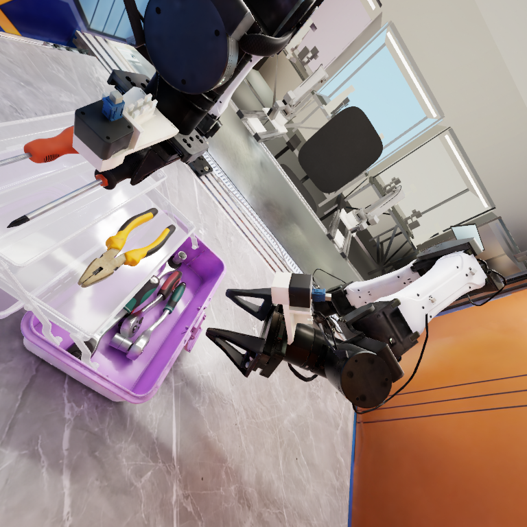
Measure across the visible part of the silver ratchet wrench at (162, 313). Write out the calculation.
Real size ≈ 14.8 cm
Edges: (129, 358), (185, 283)
Size in the image = sqrt((185 - 129)^2 + (358 - 283)^2) = 94 px
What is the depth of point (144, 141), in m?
0.240
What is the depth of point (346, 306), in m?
0.676
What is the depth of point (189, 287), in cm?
48.4
